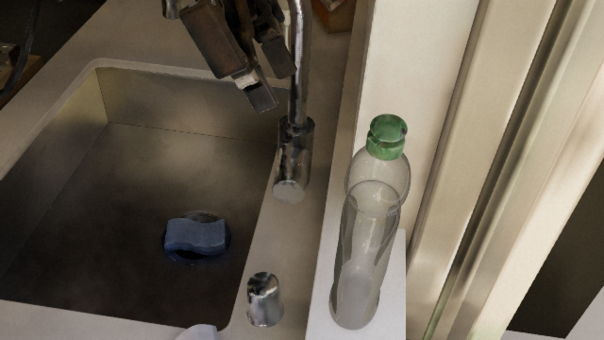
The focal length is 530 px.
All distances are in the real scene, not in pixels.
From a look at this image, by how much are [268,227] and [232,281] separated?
0.183 meters

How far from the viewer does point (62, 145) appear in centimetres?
100.7

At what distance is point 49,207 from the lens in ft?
3.242

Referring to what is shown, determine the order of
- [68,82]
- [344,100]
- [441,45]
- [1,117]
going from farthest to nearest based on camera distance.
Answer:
1. [68,82]
2. [1,117]
3. [344,100]
4. [441,45]

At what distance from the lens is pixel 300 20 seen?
2.107ft

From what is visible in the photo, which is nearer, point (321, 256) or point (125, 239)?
point (321, 256)

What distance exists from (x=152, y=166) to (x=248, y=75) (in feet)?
2.381

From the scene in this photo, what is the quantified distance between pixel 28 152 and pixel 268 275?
0.530m

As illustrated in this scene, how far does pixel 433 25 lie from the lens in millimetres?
459

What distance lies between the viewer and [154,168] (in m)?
1.091

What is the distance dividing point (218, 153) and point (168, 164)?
0.350 ft

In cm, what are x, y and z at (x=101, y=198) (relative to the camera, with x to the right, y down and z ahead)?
(-38.5, 5.5, 101.8)

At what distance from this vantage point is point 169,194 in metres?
1.042

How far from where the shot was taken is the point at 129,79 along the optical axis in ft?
3.618

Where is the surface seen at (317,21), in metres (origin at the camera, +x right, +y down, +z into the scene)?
(0.037, -0.349, 1.244)

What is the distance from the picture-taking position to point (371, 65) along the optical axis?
49.4 cm

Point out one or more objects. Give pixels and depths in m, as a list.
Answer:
- clear dish soap bottle [371, 208]: 0.415 m
- blue sponge [207, 243]: 0.938 m
- chrome tapered cylinder [261, 291]: 0.605 m
- faucet spout [302, 7]: 0.633 m

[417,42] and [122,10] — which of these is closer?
[417,42]
